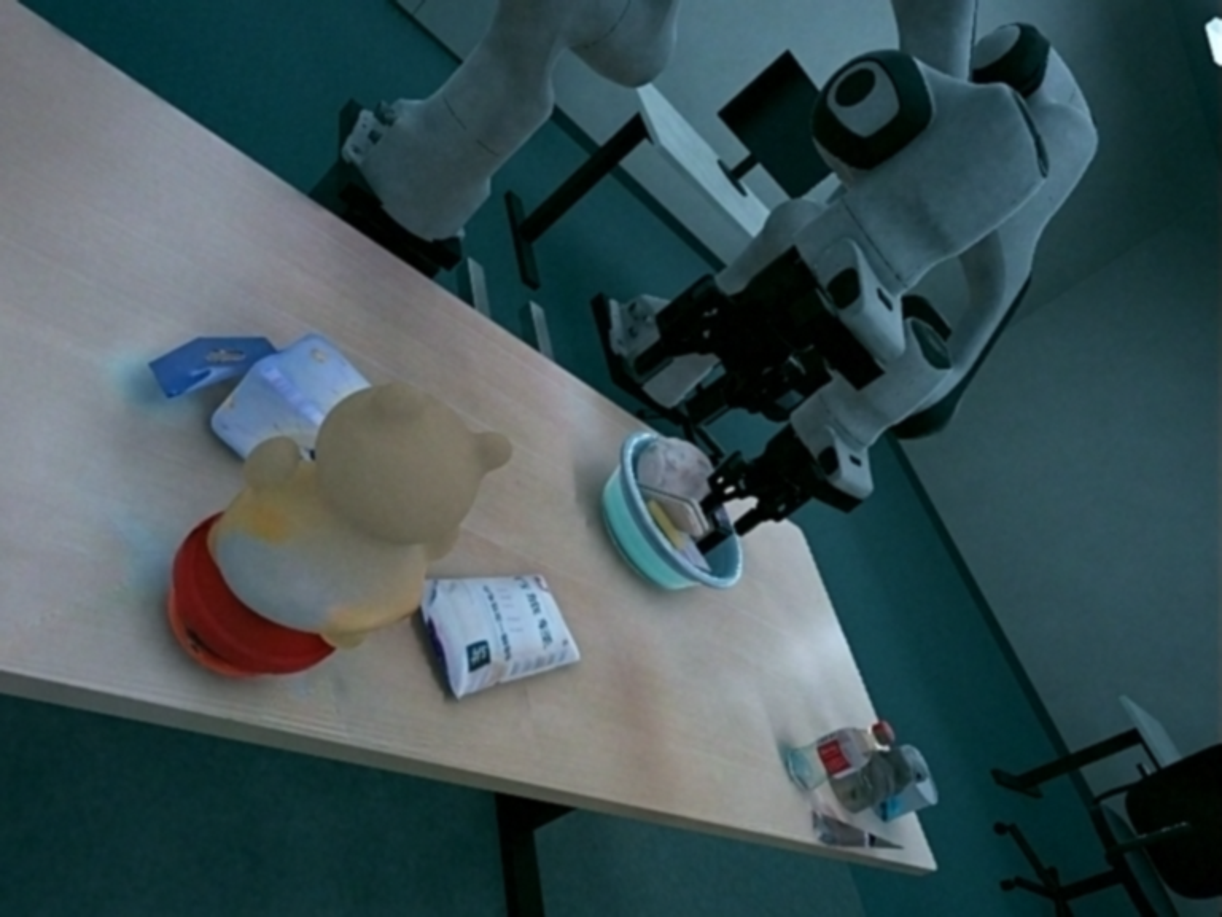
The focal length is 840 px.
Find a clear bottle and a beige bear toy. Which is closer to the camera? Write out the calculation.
Clear bottle: pixel (840, 758), depth: about 101.4 cm
Beige bear toy: pixel (373, 508), depth: about 45.0 cm
Depths: 45.0 < 101.4
Closer to the camera: beige bear toy
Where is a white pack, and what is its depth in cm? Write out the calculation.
Pixel: (478, 655)
Edges: (479, 578), (516, 678)
Span in pixels = sqrt((516 - 479)^2 + (678 - 578)^2) = 107 px
Real span: about 9.6 cm
Distance from the camera = focal length * real span / span in pixels = 840 * 9.6 / 107 = 75.4 cm
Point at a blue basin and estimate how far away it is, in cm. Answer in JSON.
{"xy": [649, 564], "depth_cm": 100.9}
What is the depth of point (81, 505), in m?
0.537
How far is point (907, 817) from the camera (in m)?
1.251
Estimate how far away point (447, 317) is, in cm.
103.6
